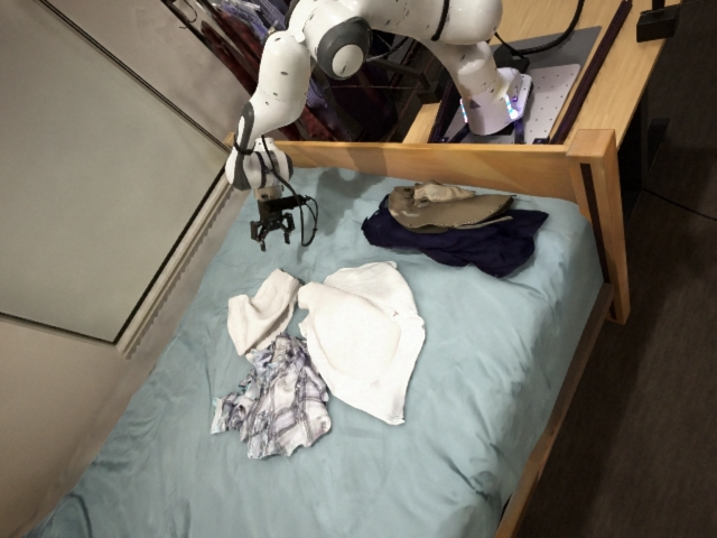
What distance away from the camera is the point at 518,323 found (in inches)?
31.90

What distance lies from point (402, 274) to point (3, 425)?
6.572ft

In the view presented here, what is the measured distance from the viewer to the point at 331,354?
3.200 ft

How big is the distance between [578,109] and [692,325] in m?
0.877

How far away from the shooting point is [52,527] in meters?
1.380

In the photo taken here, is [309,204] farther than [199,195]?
No

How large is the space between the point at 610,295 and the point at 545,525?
2.700 feet

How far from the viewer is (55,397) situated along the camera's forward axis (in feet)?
5.869

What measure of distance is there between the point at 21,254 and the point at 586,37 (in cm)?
234.8

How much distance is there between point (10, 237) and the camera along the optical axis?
158.9 centimetres

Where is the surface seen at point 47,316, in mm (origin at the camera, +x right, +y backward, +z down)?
(-1493, -1747, 229)

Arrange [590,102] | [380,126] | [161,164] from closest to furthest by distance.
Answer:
1. [590,102]
2. [161,164]
3. [380,126]

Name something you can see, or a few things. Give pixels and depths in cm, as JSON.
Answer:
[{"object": "folded white garment", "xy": [275, 315], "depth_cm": 120.1}, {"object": "hat", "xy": [443, 205], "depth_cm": 98.5}]

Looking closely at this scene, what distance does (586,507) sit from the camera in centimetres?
120.8

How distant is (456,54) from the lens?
36.75 inches

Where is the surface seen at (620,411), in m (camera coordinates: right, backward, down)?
(0.909, -1.264, 0.496)

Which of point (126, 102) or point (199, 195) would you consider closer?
point (126, 102)

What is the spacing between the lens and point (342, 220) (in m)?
1.289
